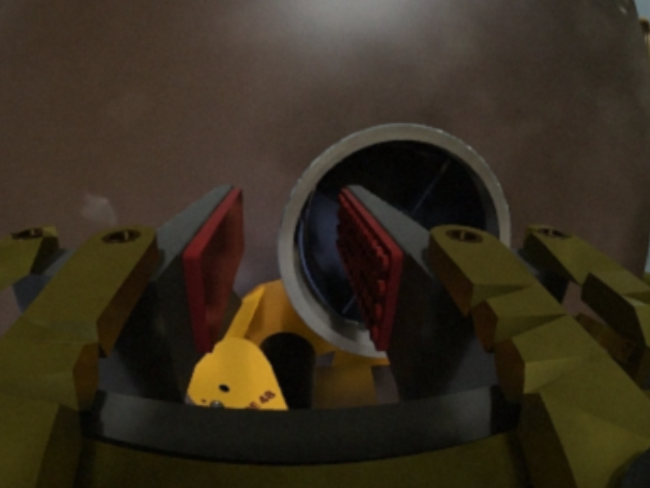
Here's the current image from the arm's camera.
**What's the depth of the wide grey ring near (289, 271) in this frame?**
4.4 in.

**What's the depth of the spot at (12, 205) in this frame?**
7.6 in.

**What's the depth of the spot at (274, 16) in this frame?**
6.9 in.

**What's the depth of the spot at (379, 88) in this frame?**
7.2 in.

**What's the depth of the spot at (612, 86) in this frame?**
7.0 in.

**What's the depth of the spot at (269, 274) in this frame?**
7.8 in.

